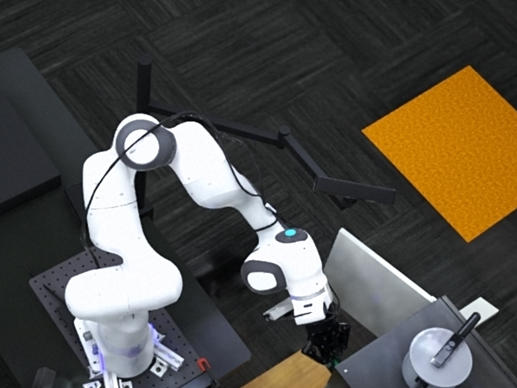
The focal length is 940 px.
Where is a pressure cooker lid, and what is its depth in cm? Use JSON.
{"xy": [439, 362], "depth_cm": 184.2}
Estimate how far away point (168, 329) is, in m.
2.419
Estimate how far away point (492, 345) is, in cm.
330.9
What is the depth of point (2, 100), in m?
2.629
